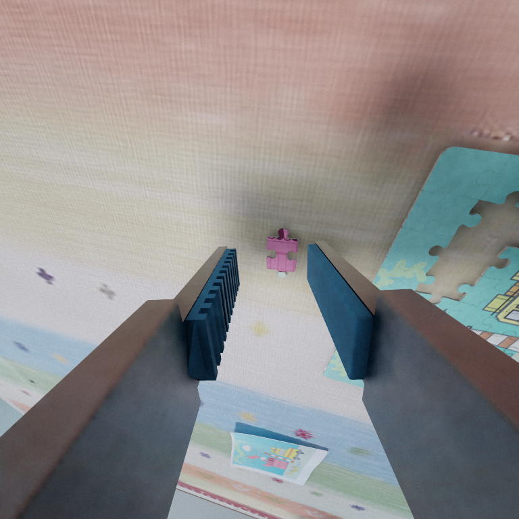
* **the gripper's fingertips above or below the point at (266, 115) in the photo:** Below.
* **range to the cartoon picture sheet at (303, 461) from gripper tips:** 11.8 inches.
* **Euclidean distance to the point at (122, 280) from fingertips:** 4.8 inches.
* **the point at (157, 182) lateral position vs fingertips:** 2.2 inches to the left.
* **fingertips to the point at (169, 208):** 2.5 inches.
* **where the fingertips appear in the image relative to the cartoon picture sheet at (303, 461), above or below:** Above.
